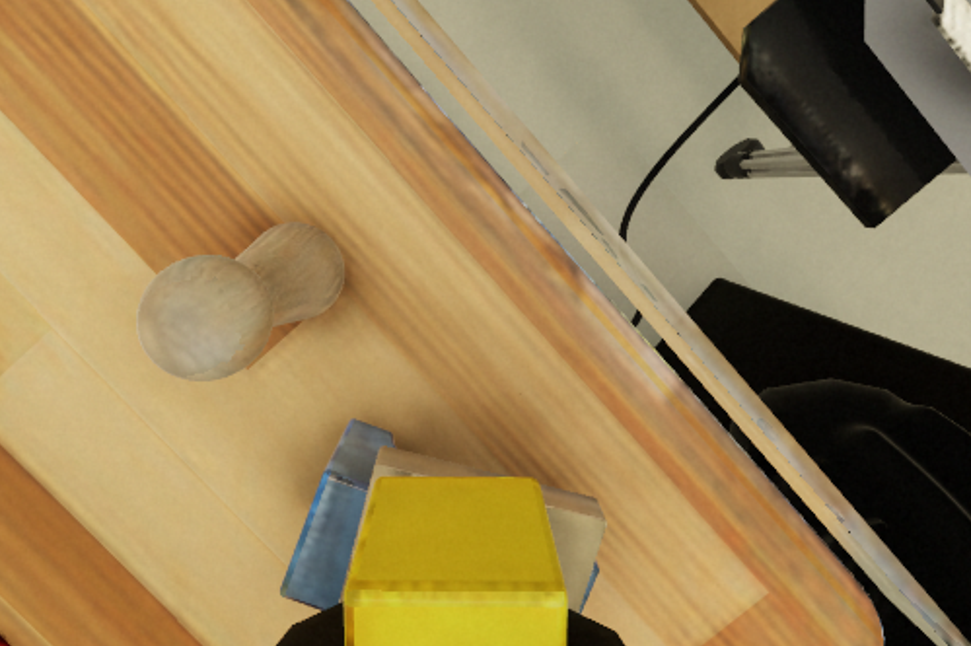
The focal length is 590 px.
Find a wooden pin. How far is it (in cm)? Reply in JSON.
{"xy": [201, 337], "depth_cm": 8.4}
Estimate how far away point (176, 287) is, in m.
0.085
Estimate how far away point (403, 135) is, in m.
0.140
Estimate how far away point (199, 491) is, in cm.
14.9
